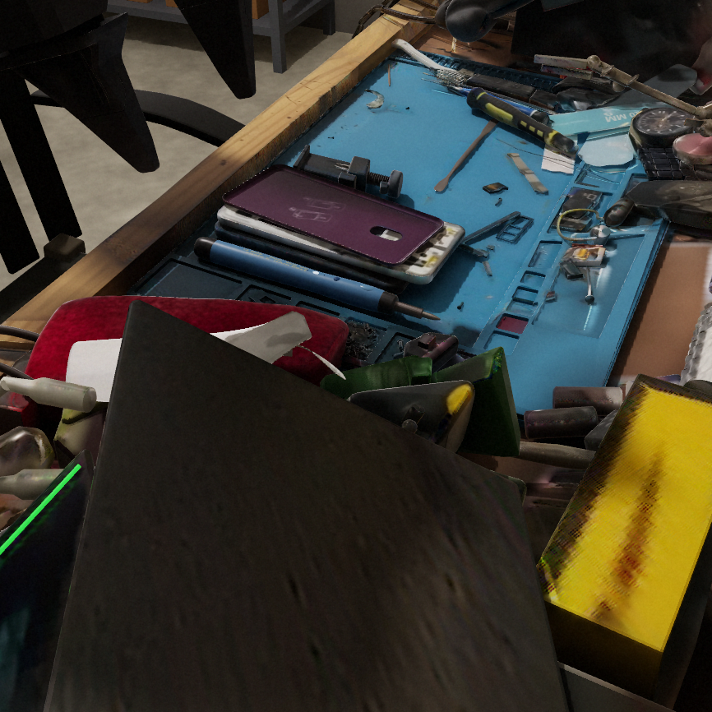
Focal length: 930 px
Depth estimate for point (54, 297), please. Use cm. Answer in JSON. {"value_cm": 56.9}
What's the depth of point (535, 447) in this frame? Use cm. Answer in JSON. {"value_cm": 47.6}
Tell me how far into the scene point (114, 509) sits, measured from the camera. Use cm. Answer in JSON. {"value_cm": 25.4}
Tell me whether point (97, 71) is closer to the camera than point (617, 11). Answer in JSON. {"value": true}
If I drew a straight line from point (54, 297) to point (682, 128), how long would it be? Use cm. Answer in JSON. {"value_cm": 50.0}
